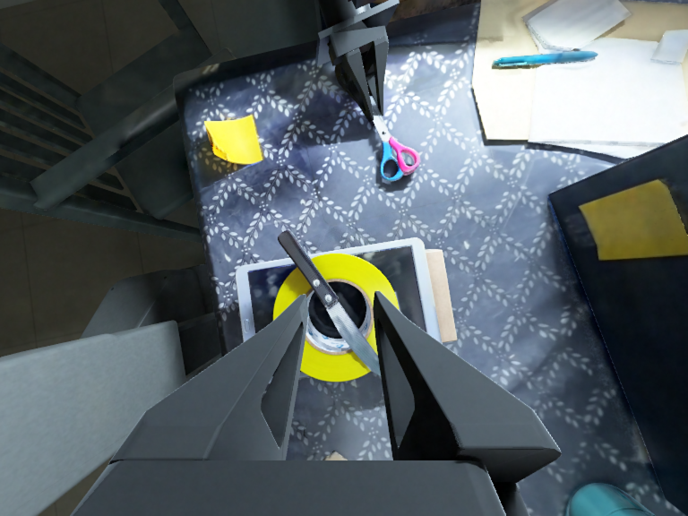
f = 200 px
From the yellow sticky note at pixel (234, 133) to the light beige box at pixel (440, 290) it is 0.386 m.
From the point at (485, 2) to the white paper at pixel (588, 21) it is 0.151 m.
From the point at (241, 106) to the cream paper folder at pixel (503, 121) it is 0.406 m.
